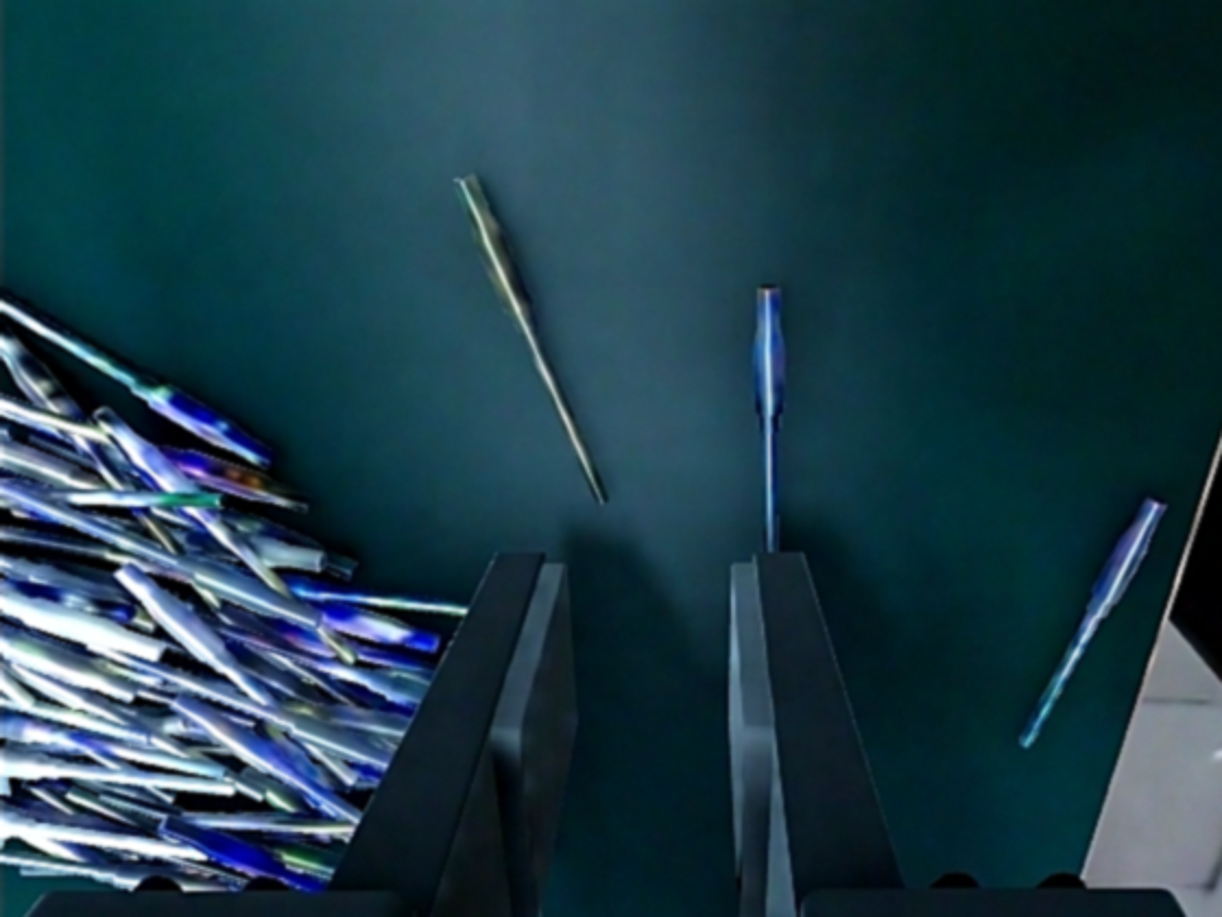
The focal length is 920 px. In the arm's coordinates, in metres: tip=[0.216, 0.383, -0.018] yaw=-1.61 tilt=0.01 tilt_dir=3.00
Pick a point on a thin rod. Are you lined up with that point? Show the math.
Thin rod: pixel (201, 570)
Where the gripper would land: (658, 559)
Offset right in the image ≈ -0.066 m
Offset up in the image ≈ 0.005 m
Image right, in the arm's axes = (cos(yaw), sin(yaw)) = (cos(-1.61), sin(-1.61)) = (-0.039, -0.999)
Image up, in the arm's axes = (-sin(yaw), cos(yaw)) = (0.999, -0.039)
Move = offset right × image right + offset up × image up = -0.066 × (-0.039, -0.999) + 0.005 × (0.999, -0.039) = (0.008, 0.066) m
Goal = tip + move = (0.216, 0.383) + (0.008, 0.066) = (0.224, 0.449) m
Distance to move = √(0.008² + 0.066²) = 0.066 m
Lined up (within 0.02 m)? 0.066 ≥ 0.02, so no
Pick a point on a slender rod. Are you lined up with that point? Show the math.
Slender rod: pixel (773, 398)
Where the gripper would land: (658, 559)
Offset right in the image ≈ 0.018 m
Offset up in the image ≈ 0.029 m
Image right, in the arm's axes = (cos(yaw), sin(yaw)) = (cos(-1.61), sin(-1.61)) = (-0.039, -0.999)
Image up, in the arm's axes = (-sin(yaw), cos(yaw)) = (0.999, -0.039)
Move = offset right × image right + offset up × image up = 0.018 × (-0.039, -0.999) + 0.029 × (0.999, -0.039) = (0.028, -0.019) m
Goal = tip + move = (0.216, 0.383) + (0.028, -0.019) = (0.244, 0.364) m
Distance to move = √(0.028² + (-0.019)²) = 0.034 m
Lined up (within 0.02 m)? 0.034 ≥ 0.02, so no
